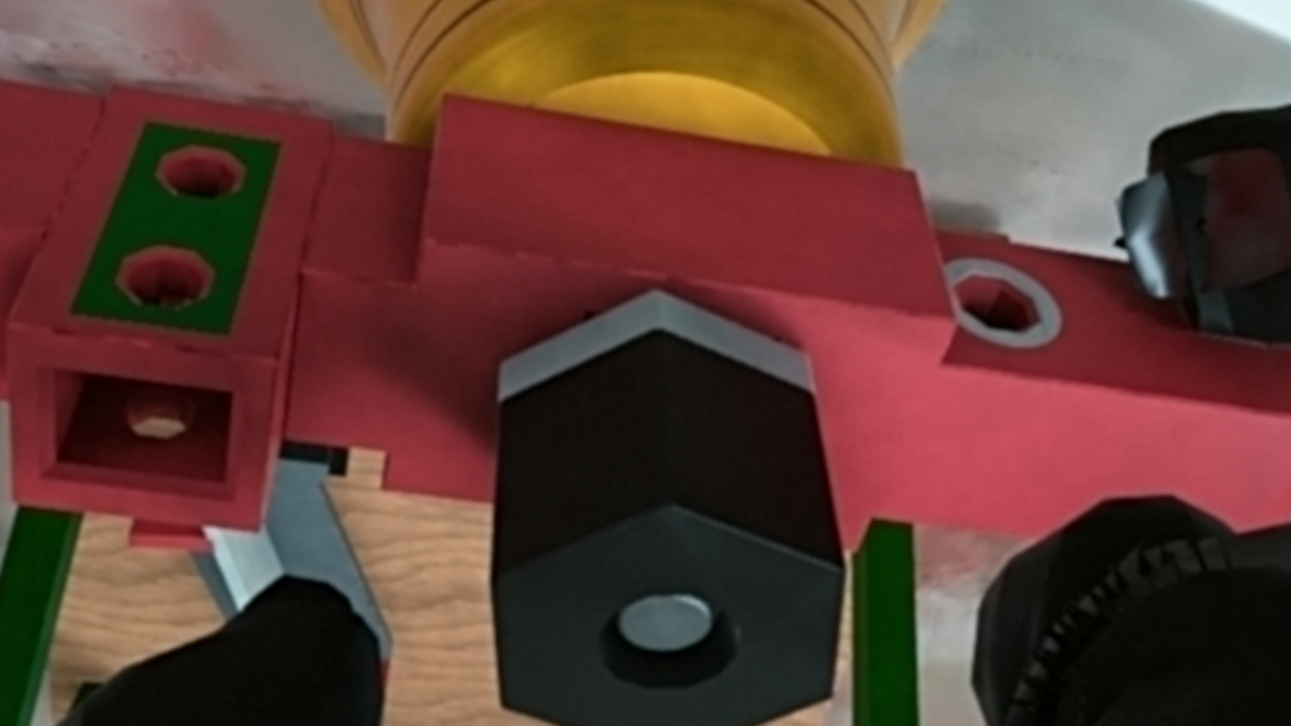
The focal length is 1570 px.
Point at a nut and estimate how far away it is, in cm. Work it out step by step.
Position in the image: (669, 418)
Edges: (492, 516), (840, 536)
Size in pixels = √((840 − 492)² + (536 − 516)²) = 349 px
Physical size ≈ 2.6 cm
Distance = focal length × physical size ÷ size in pixels = 1570 × 2.6 ÷ 349 = 11.7 cm
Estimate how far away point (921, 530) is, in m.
0.371
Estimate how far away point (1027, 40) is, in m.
0.290
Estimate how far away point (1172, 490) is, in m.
0.145
